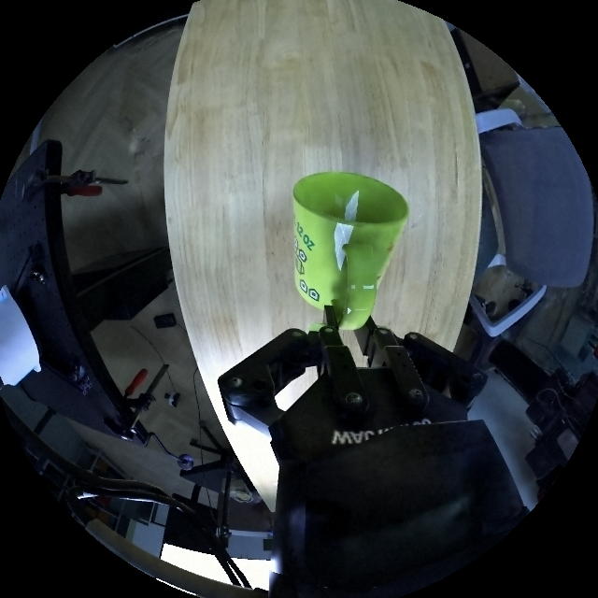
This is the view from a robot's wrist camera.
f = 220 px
Looking through the camera, the spot at 303,421 is about 6.7 centimeters away.
From the lens, the lime-green mug at 328,236 is about 12.9 centimeters away.
The office chair at 526,245 has a depth from the camera of 40.4 centimeters.
The actual distance between the lime-green mug at 328,236 and the office chair at 526,245 is close to 77.7 centimeters.
The camera sees the spot at 194,272 at a depth of 27.8 centimeters.
The range from the camera to the spot at 160,298 is 97.9 centimeters.
The range from the camera to the spot at 387,201 is 15.8 centimeters.
Given the spot at 203,322 and the spot at 408,389, the farther one from the lens is the spot at 203,322.
